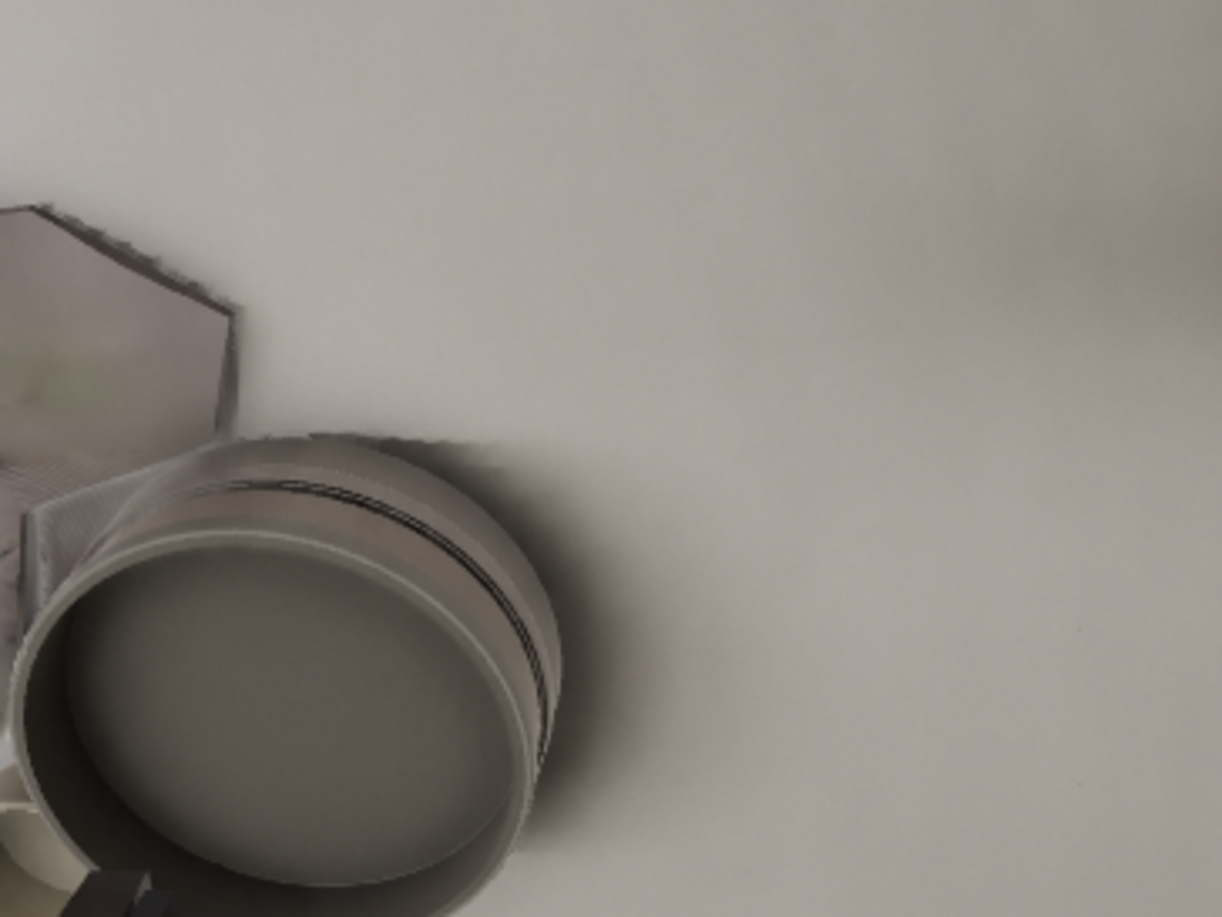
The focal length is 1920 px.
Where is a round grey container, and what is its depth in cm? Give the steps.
Position in the image: (310, 660)
Endpoints: (62, 584), (506, 860)
Size in the image = √((506 − 62)² + (860 − 584)²) = 523 px
Real size ≈ 6.8 cm
Distance from the camera = focal length × real size / size in the image = 1920 × 6.8 / 523 = 25.0 cm
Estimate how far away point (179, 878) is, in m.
0.270
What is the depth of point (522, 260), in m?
0.250
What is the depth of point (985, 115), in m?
0.241
